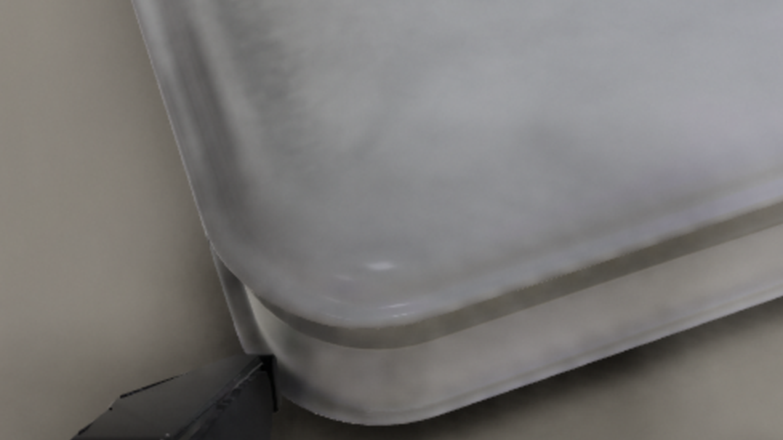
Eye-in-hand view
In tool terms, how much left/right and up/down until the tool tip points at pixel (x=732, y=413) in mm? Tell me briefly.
Adjust 16 mm to the right and 8 mm down.
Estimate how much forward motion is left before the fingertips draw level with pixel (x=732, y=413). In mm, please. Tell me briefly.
Still 7 mm.
